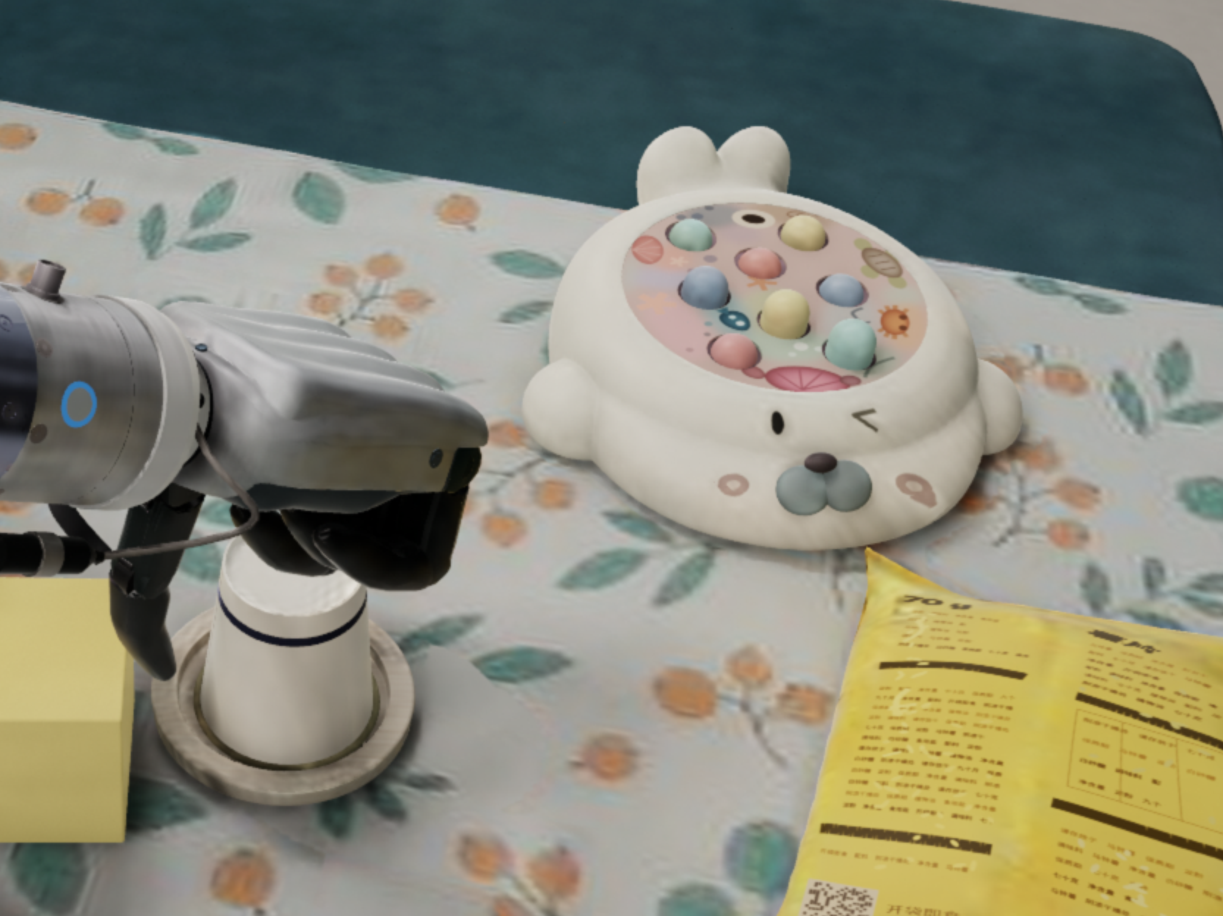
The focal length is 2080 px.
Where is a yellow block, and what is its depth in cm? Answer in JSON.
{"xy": [38, 686], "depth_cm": 73.5}
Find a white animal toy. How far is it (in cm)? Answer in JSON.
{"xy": [765, 388], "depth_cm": 91.7}
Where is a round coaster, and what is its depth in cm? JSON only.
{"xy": [385, 662], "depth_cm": 83.2}
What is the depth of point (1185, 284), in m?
1.08
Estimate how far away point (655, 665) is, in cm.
85.5
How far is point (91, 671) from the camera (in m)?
0.74
